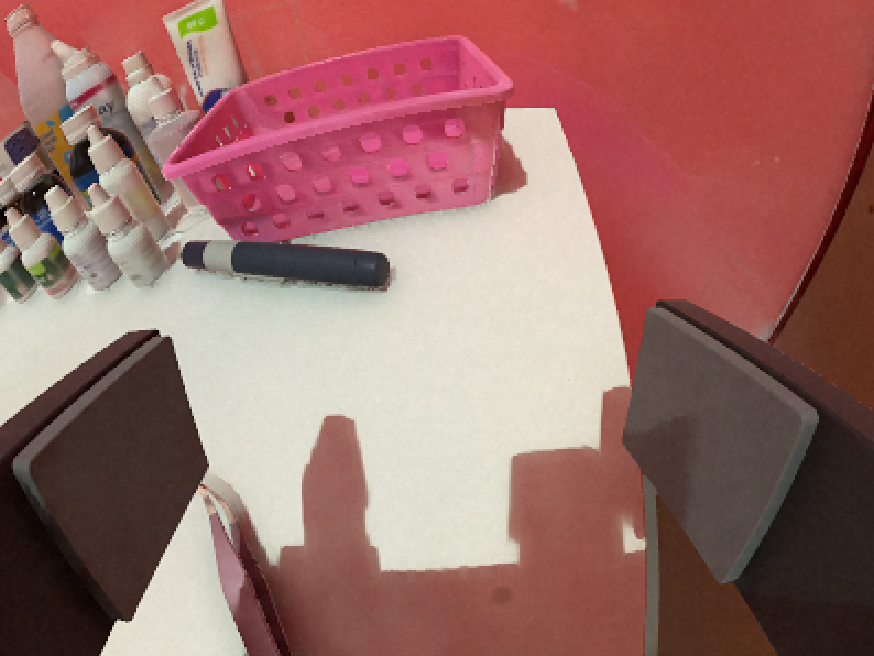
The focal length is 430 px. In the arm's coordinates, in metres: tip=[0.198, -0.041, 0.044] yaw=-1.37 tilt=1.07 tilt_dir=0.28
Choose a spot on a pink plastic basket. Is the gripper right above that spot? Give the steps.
Pink plastic basket: pixel (368, 155)
Spot straight below the gripper: (446, 501)
Error right in the picture ≈ -0.013 m
Error up in the picture ≈ 0.126 m
Picture right, in the arm's axes = (cos(yaw), sin(yaw)) = (cos(-1.37), sin(-1.37)) = (0.199, -0.980)
Picture up, in the arm's axes = (-sin(yaw), cos(yaw)) = (0.980, 0.199)
Move = error right * picture right + error up * picture up = -0.013 * (0.199, -0.980) + 0.126 * (0.980, 0.199) = (0.121, 0.038) m
Goal = tip + move = (0.198, -0.041) + (0.121, 0.038) = (0.319, -0.003) m
Length of the move = sqrt(0.121^2 + 0.038^2) = 0.127 m
Lined up (within 0.02 m)? 0.127 >= 0.02, so no
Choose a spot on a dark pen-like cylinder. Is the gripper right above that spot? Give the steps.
Dark pen-like cylinder: pixel (373, 265)
Spot straight below the gripper: (446, 501)
Error right in the picture ≈ -0.016 m
Error up in the picture ≈ 0.085 m
Picture right, in the arm's axes = (cos(yaw), sin(yaw)) = (cos(-1.37), sin(-1.37)) = (0.199, -0.980)
Picture up, in the arm's axes = (-sin(yaw), cos(yaw)) = (0.980, 0.199)
Move = error right * picture right + error up * picture up = -0.016 * (0.199, -0.980) + 0.085 * (0.980, 0.199) = (0.080, 0.033) m
Goal = tip + move = (0.198, -0.041) + (0.080, 0.033) = (0.278, -0.008) m
Length of the move = sqrt(0.080^2 + 0.033^2) = 0.087 m
Lined up (within 0.02 m)? 0.087 >= 0.02, so no
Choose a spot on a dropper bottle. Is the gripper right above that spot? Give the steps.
Dropper bottle: pixel (58, 267)
Spot straight below the gripper: (446, 501)
Error right in the picture ≈ -0.234 m
Error up in the picture ≈ 0.152 m
Picture right, in the arm's axes = (cos(yaw), sin(yaw)) = (cos(-1.37), sin(-1.37)) = (0.199, -0.980)
Picture up, in the arm's axes = (-sin(yaw), cos(yaw)) = (0.980, 0.199)
Move = error right * picture right + error up * picture up = -0.234 * (0.199, -0.980) + 0.152 * (0.980, 0.199) = (0.102, 0.260) m
Goal = tip + move = (0.198, -0.041) + (0.102, 0.260) = (0.300, 0.219) m
Length of the move = sqrt(0.102^2 + 0.260^2) = 0.279 m
Lined up (within 0.02 m)? 0.279 >= 0.02, so no
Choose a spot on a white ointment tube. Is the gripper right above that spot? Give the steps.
White ointment tube: pixel (221, 62)
Spot straight below the gripper: (446, 501)
Error right in the picture ≈ -0.105 m
Error up in the picture ≈ 0.249 m
Picture right, in the arm's axes = (cos(yaw), sin(yaw)) = (cos(-1.37), sin(-1.37)) = (0.199, -0.980)
Picture up, in the arm's axes = (-sin(yaw), cos(yaw)) = (0.980, 0.199)
Move = error right * picture right + error up * picture up = -0.105 * (0.199, -0.980) + 0.249 * (0.980, 0.199) = (0.223, 0.152) m
Goal = tip + move = (0.198, -0.041) + (0.223, 0.152) = (0.421, 0.111) m
Length of the move = sqrt(0.223^2 + 0.152^2) = 0.270 m
Lined up (within 0.02 m)? 0.270 >= 0.02, so no
